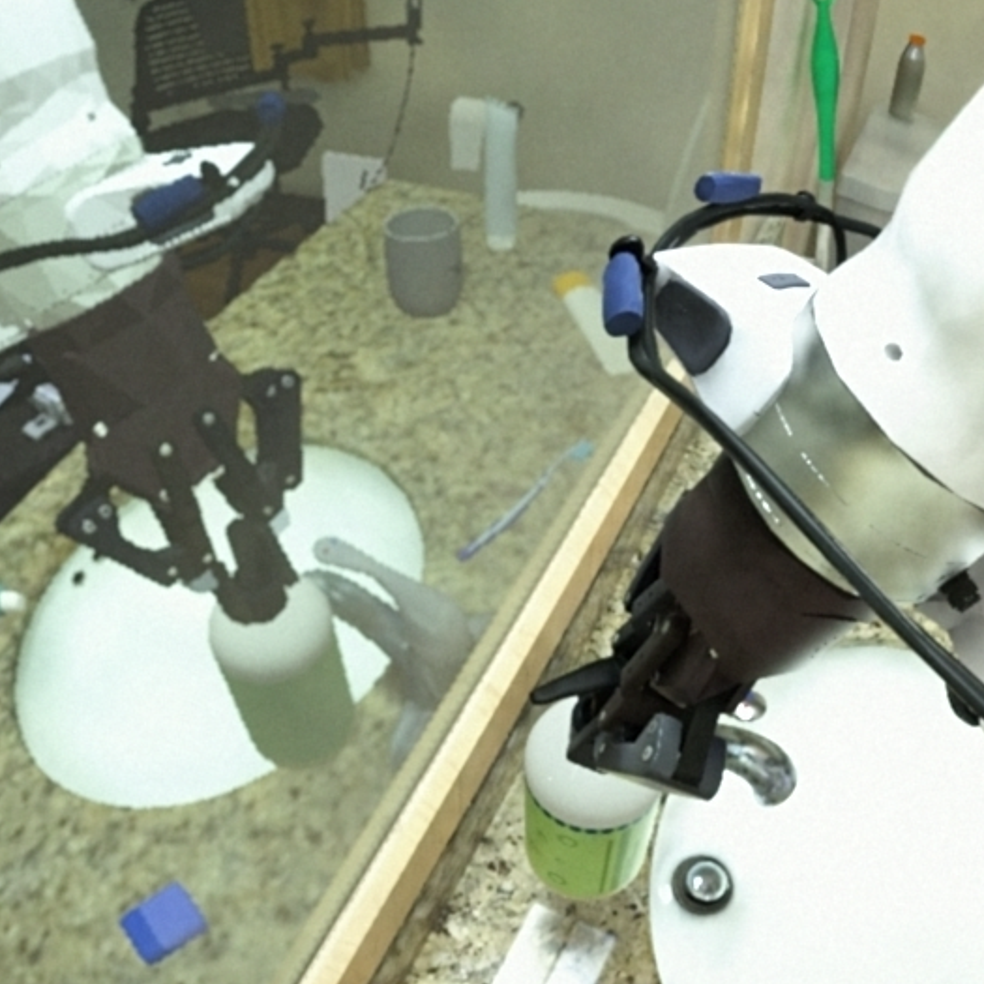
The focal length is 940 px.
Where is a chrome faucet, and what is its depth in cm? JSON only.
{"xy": [754, 761], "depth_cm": 58.6}
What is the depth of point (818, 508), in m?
0.232
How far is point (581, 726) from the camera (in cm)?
40.3
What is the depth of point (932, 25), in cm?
158.0
